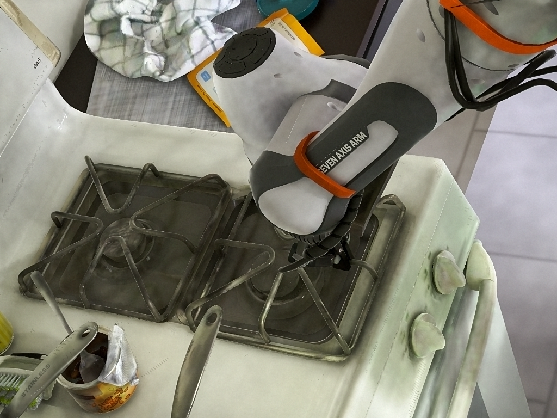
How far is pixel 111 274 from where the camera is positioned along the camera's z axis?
5.567ft

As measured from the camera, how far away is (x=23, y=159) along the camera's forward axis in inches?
70.06

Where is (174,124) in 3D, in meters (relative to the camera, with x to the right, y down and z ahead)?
(-0.159, -0.130, 2.030)

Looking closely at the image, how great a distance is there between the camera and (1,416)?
142.9 centimetres

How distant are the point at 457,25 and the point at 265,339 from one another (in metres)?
0.61

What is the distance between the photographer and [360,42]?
2033 millimetres

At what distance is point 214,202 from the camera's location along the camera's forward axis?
171.8 centimetres

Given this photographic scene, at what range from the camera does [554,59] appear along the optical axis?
9.489ft

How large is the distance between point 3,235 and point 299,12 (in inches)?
24.48

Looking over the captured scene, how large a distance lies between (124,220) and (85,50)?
580mm

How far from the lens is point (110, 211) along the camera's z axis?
1690mm

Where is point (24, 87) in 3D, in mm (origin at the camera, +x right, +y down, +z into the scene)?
(-326, -156, 1701)

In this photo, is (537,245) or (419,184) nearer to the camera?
(419,184)

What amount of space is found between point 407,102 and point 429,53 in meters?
0.04

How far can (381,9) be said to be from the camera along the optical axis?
2.09 meters

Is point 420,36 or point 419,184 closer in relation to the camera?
point 420,36

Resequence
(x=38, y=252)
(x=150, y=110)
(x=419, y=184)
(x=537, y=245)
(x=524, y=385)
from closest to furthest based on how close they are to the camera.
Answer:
(x=419, y=184), (x=38, y=252), (x=150, y=110), (x=524, y=385), (x=537, y=245)
